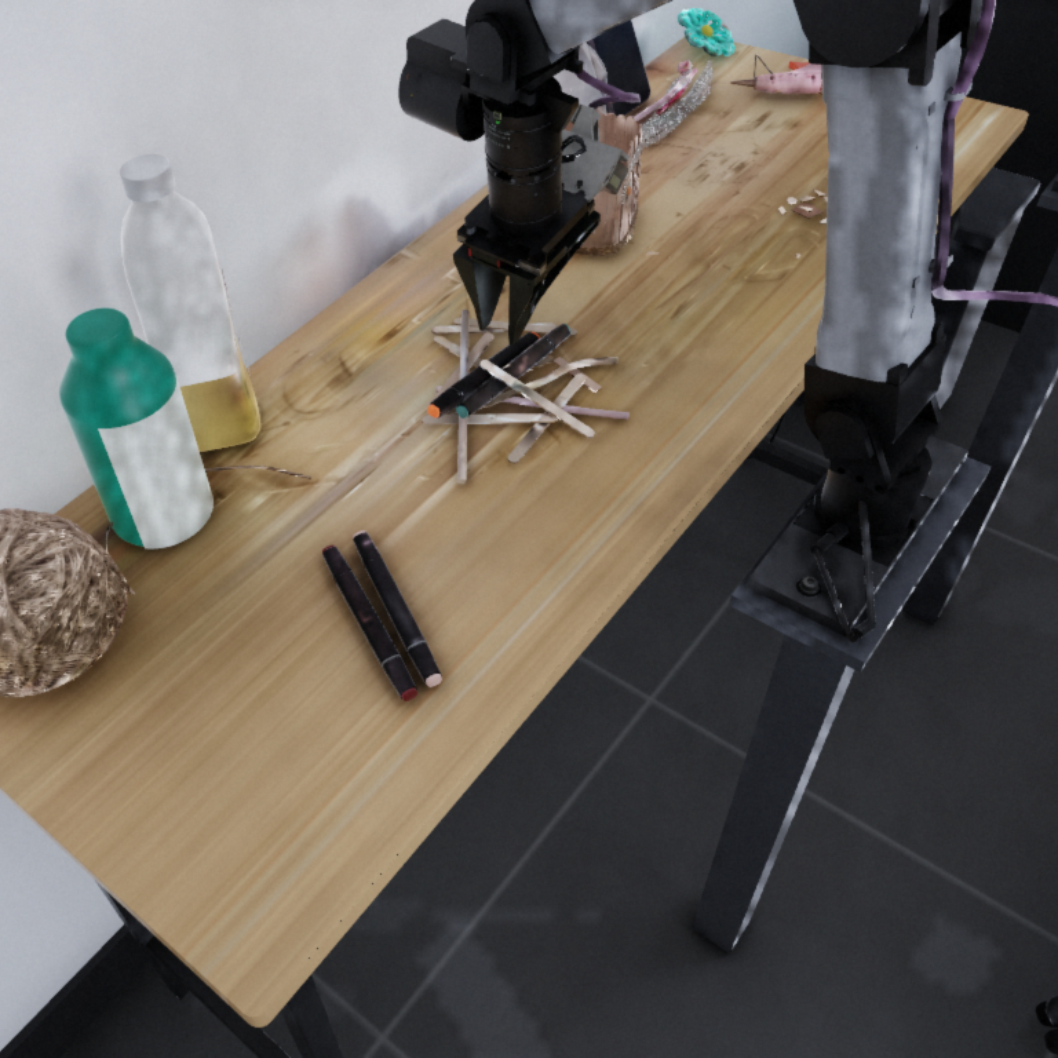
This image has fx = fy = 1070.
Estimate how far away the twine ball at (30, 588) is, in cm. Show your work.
Actual size ≈ 12.7 cm
Edge pixels: (13, 696), (43, 511)
Size in pixels = √((43 − 13)² + (696 − 511)²) = 187 px
Distance from the camera = focal length × actual size / size in pixels = 1070 × 12.7 / 187 = 72.7 cm
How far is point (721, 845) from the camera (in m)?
1.161
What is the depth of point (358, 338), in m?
0.994
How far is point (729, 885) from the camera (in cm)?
120.4
